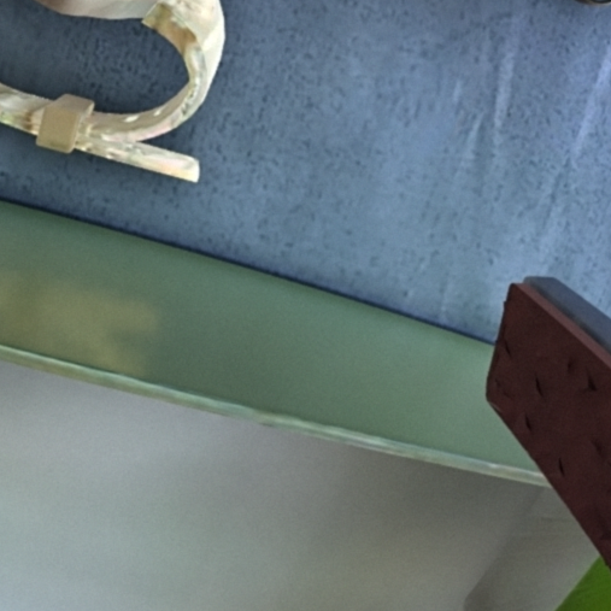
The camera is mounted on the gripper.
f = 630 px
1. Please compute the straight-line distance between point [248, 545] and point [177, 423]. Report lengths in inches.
That's roughly 2.1 inches.
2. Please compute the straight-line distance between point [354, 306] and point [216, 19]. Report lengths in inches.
That's roughly 3.2 inches.
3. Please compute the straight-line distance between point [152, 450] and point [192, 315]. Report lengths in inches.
That's roughly 2.9 inches.
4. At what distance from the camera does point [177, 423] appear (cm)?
Roughly 17.5 centimeters.
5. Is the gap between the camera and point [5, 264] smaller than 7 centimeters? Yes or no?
no
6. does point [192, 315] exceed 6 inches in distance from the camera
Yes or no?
no
